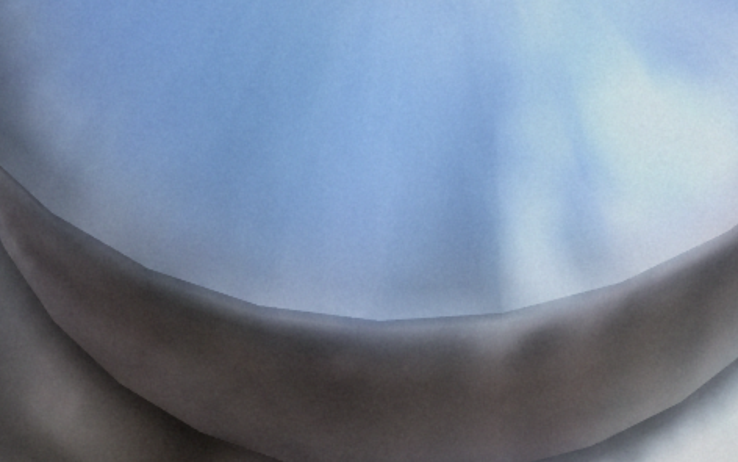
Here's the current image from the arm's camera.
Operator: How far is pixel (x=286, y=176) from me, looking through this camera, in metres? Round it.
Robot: 0.03 m.
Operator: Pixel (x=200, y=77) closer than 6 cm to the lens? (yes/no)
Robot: Yes.
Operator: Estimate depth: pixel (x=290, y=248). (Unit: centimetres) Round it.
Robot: 3 cm.
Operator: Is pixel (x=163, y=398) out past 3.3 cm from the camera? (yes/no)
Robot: Yes.
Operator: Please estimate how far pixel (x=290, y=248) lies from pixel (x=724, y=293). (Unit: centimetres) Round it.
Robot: 1 cm.
